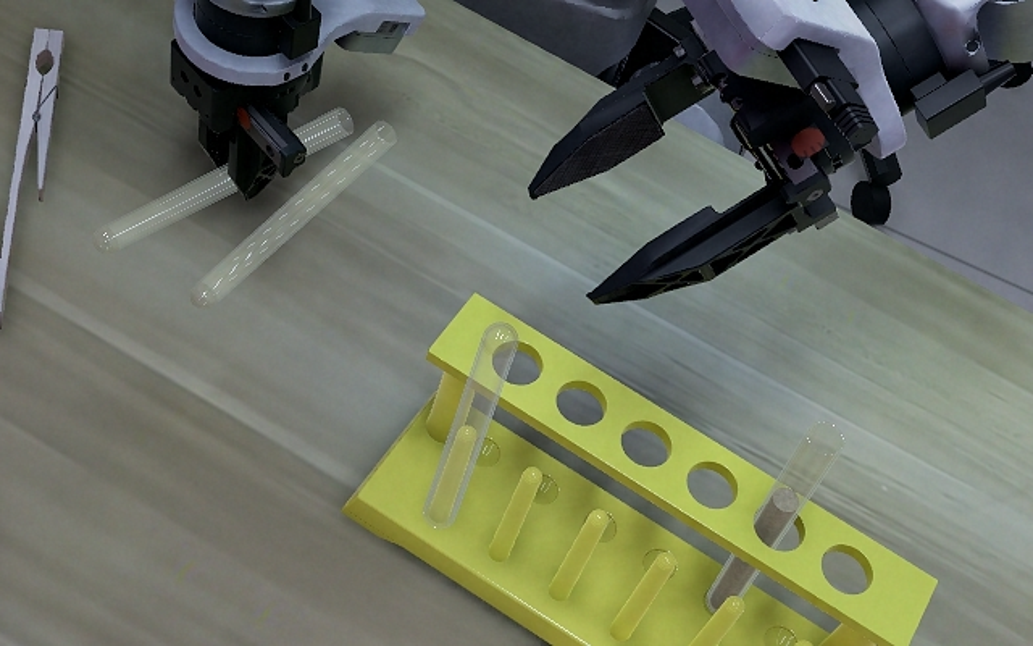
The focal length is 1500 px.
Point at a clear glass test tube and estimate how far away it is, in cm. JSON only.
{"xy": [798, 475], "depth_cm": 56.8}
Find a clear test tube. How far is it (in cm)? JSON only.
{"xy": [209, 194], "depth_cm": 73.5}
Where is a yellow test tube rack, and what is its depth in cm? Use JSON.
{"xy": [535, 543], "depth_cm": 67.2}
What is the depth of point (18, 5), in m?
0.805
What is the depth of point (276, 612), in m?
0.646
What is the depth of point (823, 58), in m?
0.447
